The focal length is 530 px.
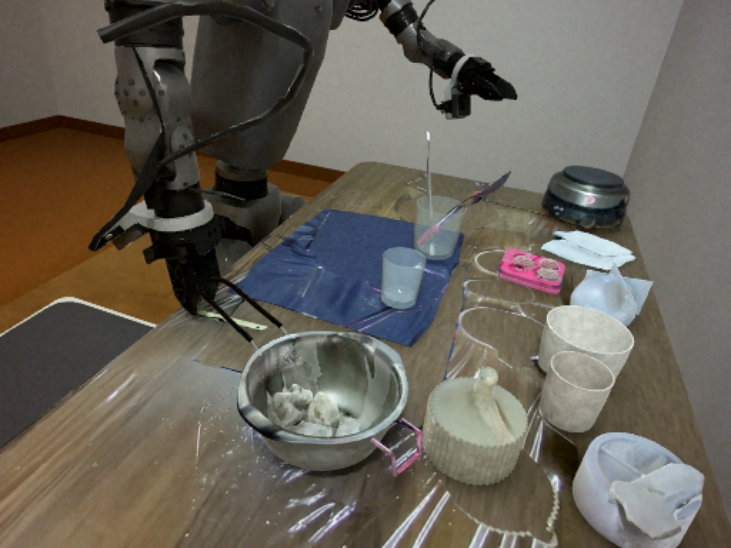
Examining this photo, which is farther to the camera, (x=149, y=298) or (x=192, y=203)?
(x=149, y=298)

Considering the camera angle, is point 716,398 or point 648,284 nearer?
point 648,284

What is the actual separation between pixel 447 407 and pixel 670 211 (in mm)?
1659

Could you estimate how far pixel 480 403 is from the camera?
0.42 m

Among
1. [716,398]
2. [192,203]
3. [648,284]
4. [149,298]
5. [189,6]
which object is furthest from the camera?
[149,298]

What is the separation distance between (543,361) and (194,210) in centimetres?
38.9

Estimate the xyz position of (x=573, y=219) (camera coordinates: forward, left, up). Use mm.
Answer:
(930, -365, 96)

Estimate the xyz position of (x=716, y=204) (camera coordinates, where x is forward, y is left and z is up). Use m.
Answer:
(1.386, -0.916, 0.181)

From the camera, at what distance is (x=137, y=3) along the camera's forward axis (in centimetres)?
43.9

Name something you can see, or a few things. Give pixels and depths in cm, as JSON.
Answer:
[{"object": "metal pot", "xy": [363, 380], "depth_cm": 48.1}, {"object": "beige cup", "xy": [577, 401], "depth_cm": 46.5}, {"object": "cream ribbed cylinder", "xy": [470, 424], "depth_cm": 41.7}, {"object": "off-white chunk", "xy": [297, 397], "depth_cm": 45.6}, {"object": "clear cup", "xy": [406, 288], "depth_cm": 62.2}]

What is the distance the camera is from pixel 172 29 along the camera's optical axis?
46.2 centimetres

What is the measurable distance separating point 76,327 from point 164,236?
1.893 feet

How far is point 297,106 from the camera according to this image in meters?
0.83

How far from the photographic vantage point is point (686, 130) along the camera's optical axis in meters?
1.80

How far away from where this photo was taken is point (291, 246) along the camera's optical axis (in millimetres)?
761

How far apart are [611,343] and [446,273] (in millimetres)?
237

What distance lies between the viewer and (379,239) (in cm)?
81.1

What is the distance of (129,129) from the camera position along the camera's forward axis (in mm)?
481
